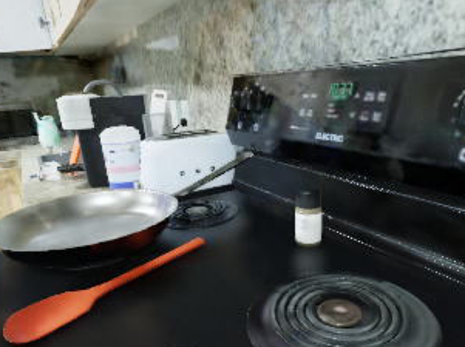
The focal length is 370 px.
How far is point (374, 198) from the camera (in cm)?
58.2
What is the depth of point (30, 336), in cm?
41.1
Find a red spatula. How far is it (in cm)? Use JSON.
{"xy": [56, 315], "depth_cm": 44.5}
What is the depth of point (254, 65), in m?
0.928
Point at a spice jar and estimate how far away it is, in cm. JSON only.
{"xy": [306, 198], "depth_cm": 57.5}
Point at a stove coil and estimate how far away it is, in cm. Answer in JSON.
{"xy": [323, 336], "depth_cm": 37.7}
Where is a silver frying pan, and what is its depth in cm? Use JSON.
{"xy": [67, 236], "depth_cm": 66.7}
